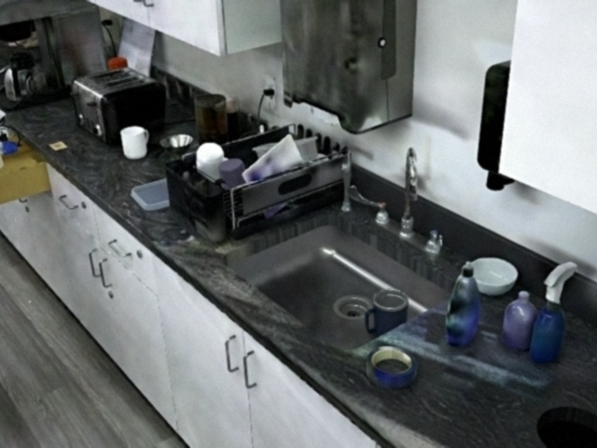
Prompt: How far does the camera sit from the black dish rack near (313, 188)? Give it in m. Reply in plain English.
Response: The camera is 2.16 m from the black dish rack near (313, 188).

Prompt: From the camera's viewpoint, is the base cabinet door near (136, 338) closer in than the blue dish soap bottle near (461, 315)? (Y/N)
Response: N

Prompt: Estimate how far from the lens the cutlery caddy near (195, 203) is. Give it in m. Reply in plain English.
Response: 2.05 m from the camera.

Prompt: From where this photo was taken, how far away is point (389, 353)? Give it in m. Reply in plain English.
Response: Close to 1.61 m.

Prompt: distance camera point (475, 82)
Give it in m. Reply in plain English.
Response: Around 1.77 m.

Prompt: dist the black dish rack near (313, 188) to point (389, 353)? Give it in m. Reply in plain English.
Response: Somewhere around 0.69 m.

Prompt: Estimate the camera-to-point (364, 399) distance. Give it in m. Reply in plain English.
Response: It's 1.51 m away.

